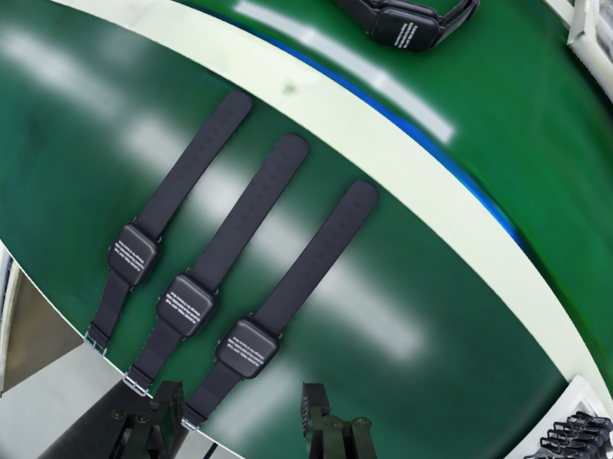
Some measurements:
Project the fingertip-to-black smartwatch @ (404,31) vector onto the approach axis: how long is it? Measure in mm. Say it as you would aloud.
Sixty-eight millimetres.
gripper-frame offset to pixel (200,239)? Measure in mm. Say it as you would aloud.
Left: thirty-six millimetres, then up: fifty-three millimetres, then forward: ninety-seven millimetres.
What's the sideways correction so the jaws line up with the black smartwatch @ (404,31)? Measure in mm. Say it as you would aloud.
Right: one hundred millimetres.
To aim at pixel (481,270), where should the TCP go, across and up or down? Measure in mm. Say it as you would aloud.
Right: one hundred sixty-six millimetres, then up: thirty-seven millimetres.
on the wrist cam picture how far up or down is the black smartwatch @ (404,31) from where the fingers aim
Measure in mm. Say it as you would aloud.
Up: one hundred ninety-eight millimetres.
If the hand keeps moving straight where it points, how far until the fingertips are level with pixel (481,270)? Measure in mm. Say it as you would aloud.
Sixty-seven millimetres.
